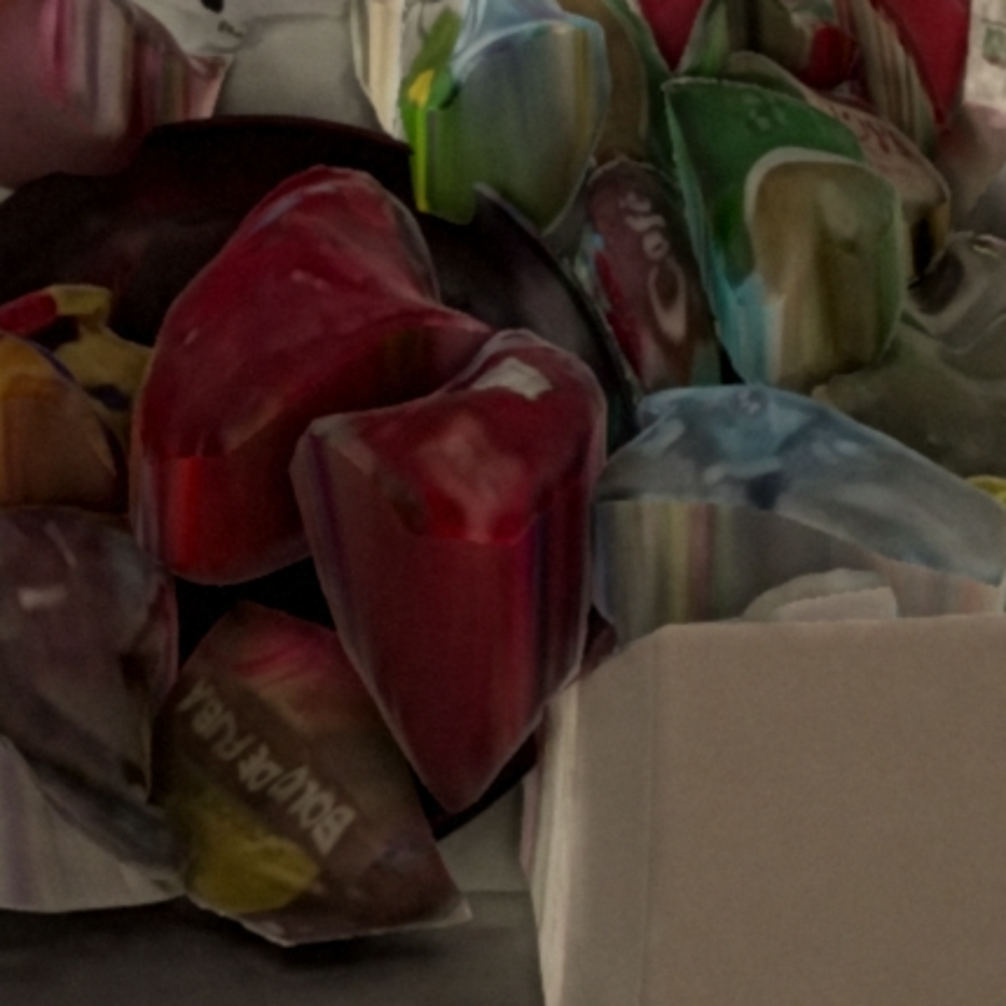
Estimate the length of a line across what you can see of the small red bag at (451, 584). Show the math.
Actual size: about 7.7 cm
Edges: (339, 638), (589, 520)
Apparent size = sqrt((589 - 339)^2 + (638 - 520)^2) = 276 px
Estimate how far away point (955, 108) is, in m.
0.30
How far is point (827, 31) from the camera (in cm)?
32.2
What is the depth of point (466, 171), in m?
0.32
